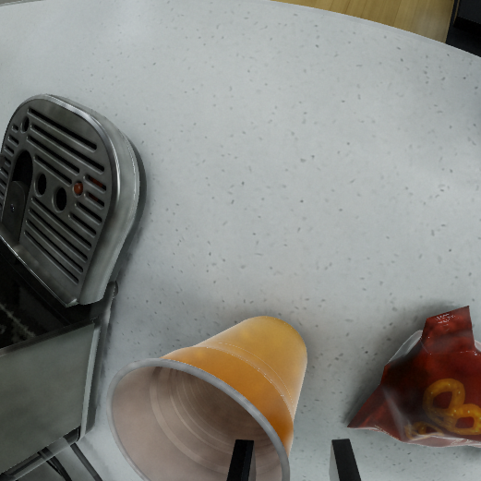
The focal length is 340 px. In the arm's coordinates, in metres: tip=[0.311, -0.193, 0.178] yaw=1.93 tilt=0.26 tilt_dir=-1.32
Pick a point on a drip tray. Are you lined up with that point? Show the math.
Drip tray: at (71, 224)
Where the gripper would land: (333, 347)
Error right in the image ~ -0.188 m
Error up in the image ~ 0.085 m
Image right, in the arm's axes = (cos(yaw), sin(yaw)) = (cos(1.93), sin(1.93)) = (-0.352, 0.936)
Image up, in the arm's axes = (-sin(yaw), cos(yaw)) = (-0.936, -0.352)
Move = error right * image right + error up * image up = -0.188 * (-0.352, 0.936) + 0.085 * (-0.936, -0.352) = (-0.013, -0.206) m
New position = tip + move = (0.311, -0.193) + (-0.013, -0.206) = (0.298, -0.399) m
Distance to move = sqrt((-0.013)**2 + (-0.206)**2) = 0.206 m
Lined up (within 0.02 m)? 0.206 >= 0.02, so no
